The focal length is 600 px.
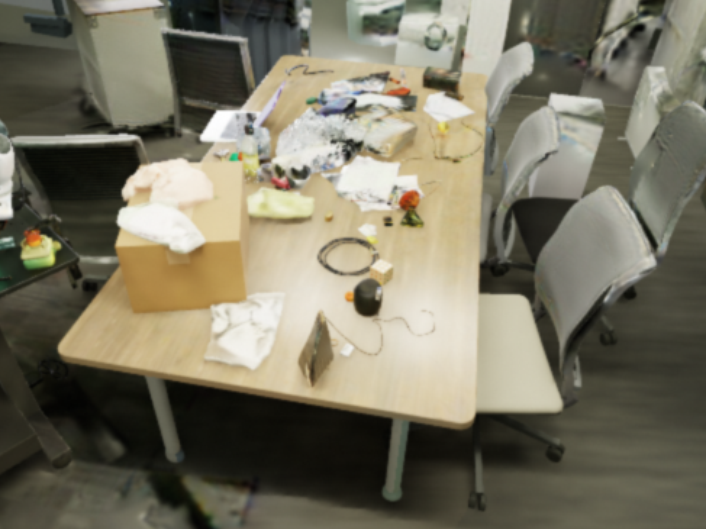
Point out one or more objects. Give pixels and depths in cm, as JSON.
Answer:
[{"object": "white sheets", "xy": [380, 180], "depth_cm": 249.5}, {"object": "yellow-green sheet", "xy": [274, 209], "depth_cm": 224.0}, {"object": "large dark angular speaker", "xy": [321, 348], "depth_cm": 160.6}, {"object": "stop button", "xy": [39, 257], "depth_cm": 170.5}, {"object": "white cloth", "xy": [248, 319], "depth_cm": 183.1}, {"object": "brown cardboard box", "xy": [151, 270], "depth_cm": 177.3}]

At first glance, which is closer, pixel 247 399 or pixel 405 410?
pixel 405 410

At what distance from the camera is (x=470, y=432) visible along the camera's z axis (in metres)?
2.415

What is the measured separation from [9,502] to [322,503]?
43.90 inches

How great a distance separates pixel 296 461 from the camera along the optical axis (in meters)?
2.296

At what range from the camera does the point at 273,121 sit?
2.920m

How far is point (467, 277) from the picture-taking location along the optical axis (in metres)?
2.046

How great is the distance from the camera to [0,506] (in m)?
2.130

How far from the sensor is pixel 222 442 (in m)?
2.352

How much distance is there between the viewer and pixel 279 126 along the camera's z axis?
9.431ft

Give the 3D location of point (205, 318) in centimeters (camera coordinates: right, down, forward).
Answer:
(-45.8, 16.6, 186.6)

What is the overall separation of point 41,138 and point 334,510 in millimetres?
1632

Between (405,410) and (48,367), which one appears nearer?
(405,410)

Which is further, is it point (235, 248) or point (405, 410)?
point (235, 248)

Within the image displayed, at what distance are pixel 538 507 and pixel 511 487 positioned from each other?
0.378 ft

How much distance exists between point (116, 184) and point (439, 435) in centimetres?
159.1

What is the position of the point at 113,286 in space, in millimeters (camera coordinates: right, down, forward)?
(-782, 71, 1970)

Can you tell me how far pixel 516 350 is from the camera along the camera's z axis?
2.116 metres
